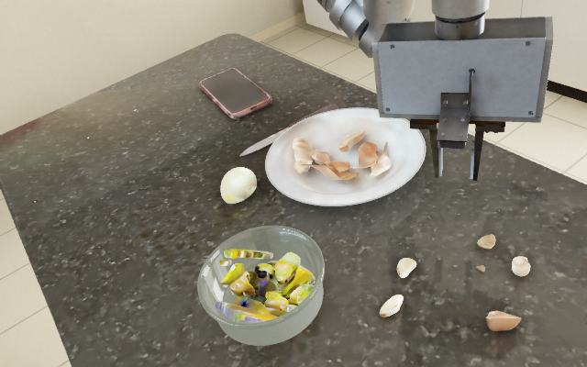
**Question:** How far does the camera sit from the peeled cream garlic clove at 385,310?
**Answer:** Around 505 mm.

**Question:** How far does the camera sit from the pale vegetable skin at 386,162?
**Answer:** Around 686 mm.

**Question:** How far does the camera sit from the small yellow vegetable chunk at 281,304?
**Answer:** Around 512 mm.

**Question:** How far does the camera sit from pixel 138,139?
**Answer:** Around 890 mm.

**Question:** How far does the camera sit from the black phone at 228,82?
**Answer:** Around 975 mm.

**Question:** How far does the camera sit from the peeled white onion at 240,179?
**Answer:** Around 688 mm.

